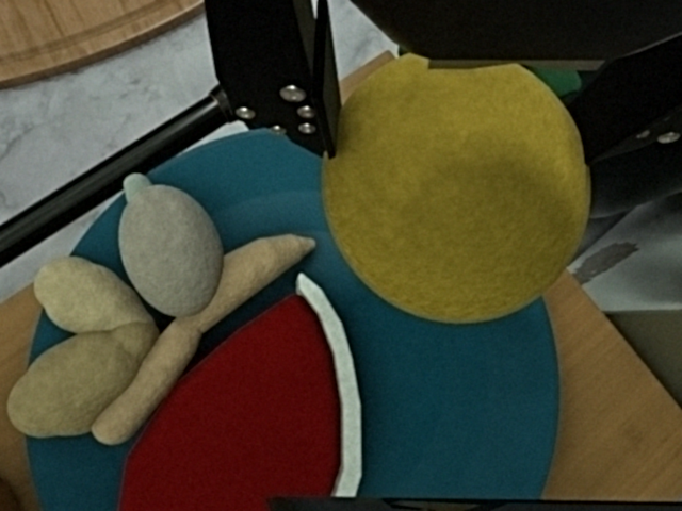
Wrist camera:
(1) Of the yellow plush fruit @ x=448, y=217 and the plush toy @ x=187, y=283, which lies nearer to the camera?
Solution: The yellow plush fruit.
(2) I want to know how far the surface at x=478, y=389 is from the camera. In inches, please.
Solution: About 8.3 in.
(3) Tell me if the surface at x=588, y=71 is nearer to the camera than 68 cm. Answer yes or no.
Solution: Yes.
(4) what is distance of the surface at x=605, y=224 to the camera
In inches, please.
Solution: About 15.0 in.
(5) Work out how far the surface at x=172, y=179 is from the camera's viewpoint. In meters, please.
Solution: About 0.207 m.
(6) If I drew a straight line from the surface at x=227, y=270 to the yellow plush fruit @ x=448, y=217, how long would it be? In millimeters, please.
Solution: About 111 mm.
